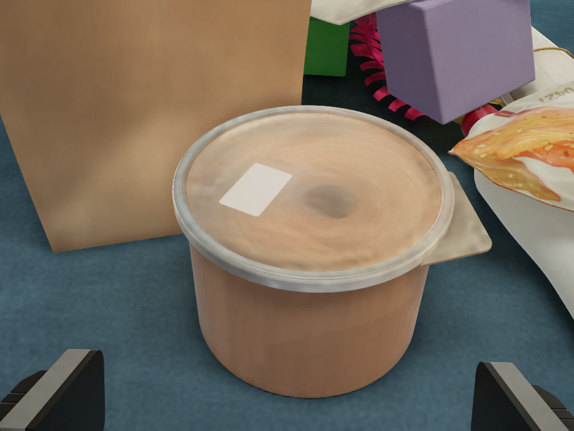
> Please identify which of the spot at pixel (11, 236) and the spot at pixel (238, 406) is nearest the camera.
spot at pixel (238, 406)
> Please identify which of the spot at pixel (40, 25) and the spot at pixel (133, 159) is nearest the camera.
spot at pixel (40, 25)
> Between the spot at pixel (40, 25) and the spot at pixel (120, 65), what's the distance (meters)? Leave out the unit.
0.027
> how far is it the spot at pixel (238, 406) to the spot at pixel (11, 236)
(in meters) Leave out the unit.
0.124
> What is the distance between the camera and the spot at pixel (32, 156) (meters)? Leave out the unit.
0.217
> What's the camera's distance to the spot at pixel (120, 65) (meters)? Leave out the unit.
0.203
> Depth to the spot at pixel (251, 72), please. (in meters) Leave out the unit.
0.215
